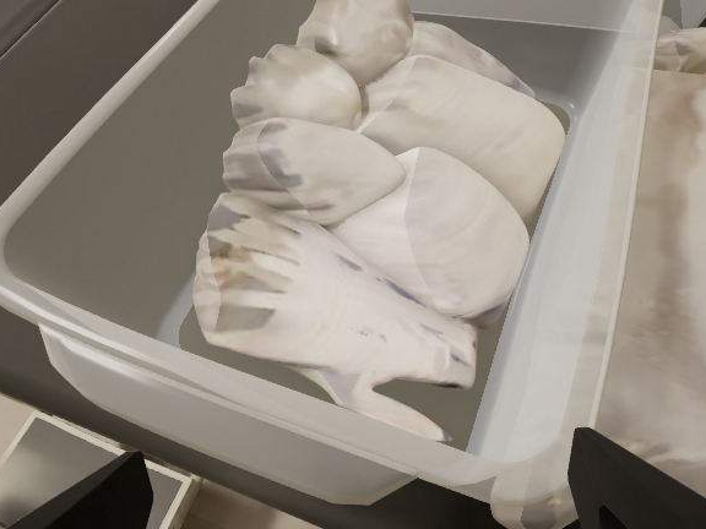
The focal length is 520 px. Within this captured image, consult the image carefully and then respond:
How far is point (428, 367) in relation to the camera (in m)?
0.302

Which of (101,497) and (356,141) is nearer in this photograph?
(101,497)

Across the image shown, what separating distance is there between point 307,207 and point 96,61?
1.011 ft

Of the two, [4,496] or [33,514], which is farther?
[4,496]

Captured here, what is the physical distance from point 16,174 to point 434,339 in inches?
14.82

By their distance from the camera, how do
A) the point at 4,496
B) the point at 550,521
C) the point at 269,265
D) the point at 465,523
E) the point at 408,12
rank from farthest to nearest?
the point at 4,496
the point at 408,12
the point at 269,265
the point at 465,523
the point at 550,521

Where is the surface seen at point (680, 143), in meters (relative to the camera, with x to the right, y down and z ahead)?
(0.206, -0.076, 0.320)

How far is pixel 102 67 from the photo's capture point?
50.3cm

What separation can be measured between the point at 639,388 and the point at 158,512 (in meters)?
0.822

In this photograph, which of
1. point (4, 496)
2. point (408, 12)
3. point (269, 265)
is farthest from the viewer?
point (4, 496)

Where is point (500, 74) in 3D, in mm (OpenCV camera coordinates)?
(124, -159, 429)

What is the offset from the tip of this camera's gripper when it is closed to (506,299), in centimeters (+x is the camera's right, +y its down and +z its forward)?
(9.8, -1.9, 21.9)

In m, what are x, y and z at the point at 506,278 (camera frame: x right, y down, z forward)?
(0.095, 0.009, 0.316)

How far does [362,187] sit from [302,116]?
0.238 ft

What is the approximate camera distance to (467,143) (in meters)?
0.343

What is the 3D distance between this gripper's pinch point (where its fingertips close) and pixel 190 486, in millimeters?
877

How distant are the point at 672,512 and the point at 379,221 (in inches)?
10.65

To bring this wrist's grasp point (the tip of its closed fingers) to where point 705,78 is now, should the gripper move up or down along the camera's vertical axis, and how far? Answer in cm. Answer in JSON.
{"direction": "up", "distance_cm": 17.3}

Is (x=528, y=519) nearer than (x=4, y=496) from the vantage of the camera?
Yes

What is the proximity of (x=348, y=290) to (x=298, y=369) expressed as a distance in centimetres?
5.7

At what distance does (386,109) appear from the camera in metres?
0.370

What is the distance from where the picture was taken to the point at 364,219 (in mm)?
342

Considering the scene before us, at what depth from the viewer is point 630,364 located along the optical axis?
265 mm

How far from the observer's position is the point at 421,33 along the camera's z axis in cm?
41.2

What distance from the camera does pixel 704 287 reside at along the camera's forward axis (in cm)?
27.3

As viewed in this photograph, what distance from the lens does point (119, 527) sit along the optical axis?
99 millimetres

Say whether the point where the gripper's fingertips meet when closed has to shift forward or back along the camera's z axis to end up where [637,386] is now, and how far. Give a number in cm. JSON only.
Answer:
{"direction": "forward", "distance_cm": 14.9}
